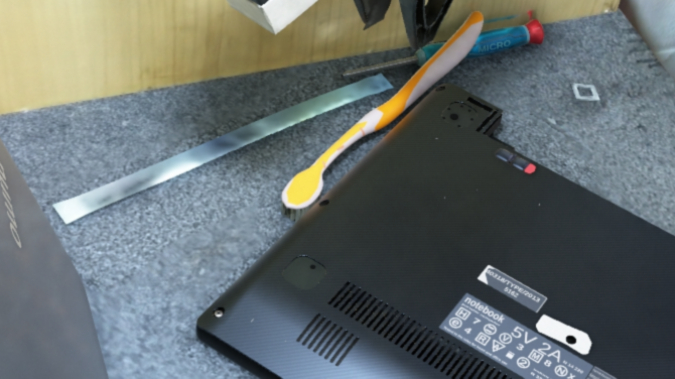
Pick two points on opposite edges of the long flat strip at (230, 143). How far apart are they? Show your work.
True size: about 19.7 cm
Endpoints: (59, 214), (386, 79)
Size in pixels = sqrt((386 - 59)^2 + (214 - 79)^2) = 354 px
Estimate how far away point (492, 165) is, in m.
0.652
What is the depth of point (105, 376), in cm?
53.4
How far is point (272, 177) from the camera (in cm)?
64.8
